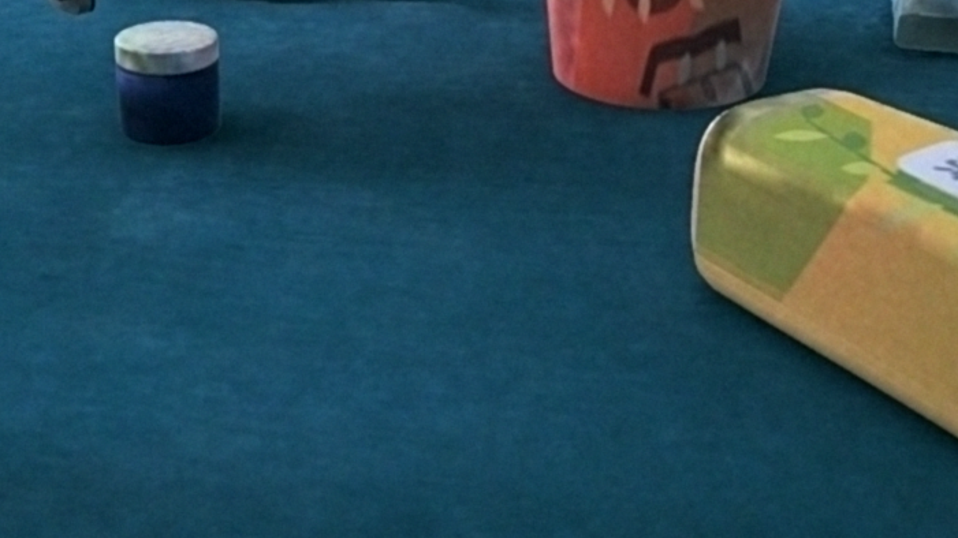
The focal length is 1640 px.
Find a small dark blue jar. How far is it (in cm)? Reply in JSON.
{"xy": [153, 119], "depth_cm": 60.9}
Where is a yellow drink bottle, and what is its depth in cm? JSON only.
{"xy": [946, 258], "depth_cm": 40.0}
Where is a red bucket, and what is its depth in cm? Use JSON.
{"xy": [690, 36], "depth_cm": 62.3}
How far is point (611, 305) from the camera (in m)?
0.488
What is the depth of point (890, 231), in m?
0.415
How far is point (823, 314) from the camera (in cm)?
44.2
